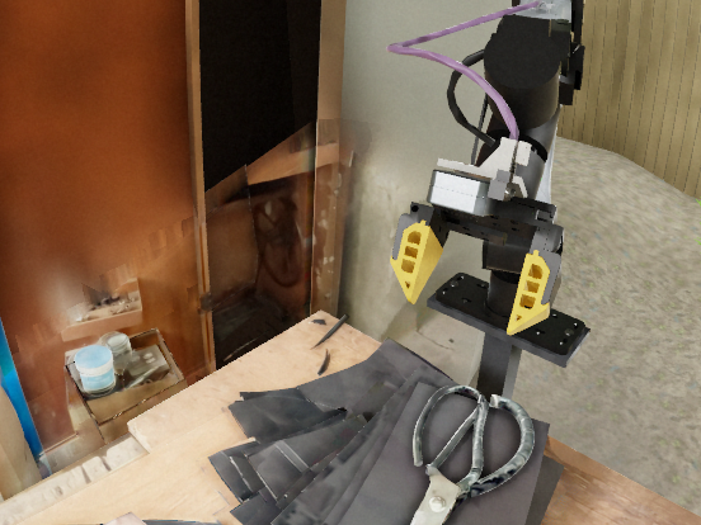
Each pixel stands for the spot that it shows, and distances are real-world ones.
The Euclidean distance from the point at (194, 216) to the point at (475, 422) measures 1.09 meters.
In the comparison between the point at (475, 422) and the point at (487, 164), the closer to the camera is the point at (487, 164).
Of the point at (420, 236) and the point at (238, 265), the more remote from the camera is the point at (238, 265).
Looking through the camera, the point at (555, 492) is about 0.54 meters away.
